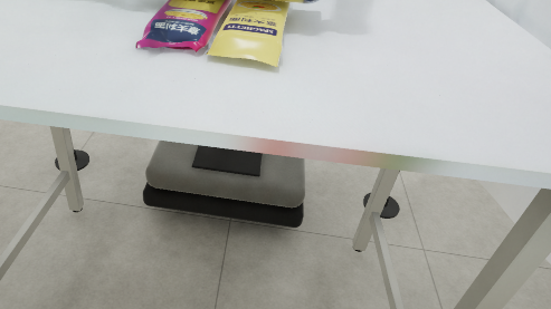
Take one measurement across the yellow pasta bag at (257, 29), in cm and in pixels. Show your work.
Real size ≈ 8.5 cm
Opposite edges: (222, 23), (282, 34)
Size in the image = √((282 − 222)² + (34 − 23)²) = 61 px
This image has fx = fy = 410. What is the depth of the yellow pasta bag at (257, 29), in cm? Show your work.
Depth = focal length × real size / size in the image = 410 × 8.5 / 61 = 57.1 cm
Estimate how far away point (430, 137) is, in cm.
42.3
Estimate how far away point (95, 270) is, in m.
1.138
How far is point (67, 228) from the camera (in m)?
1.251
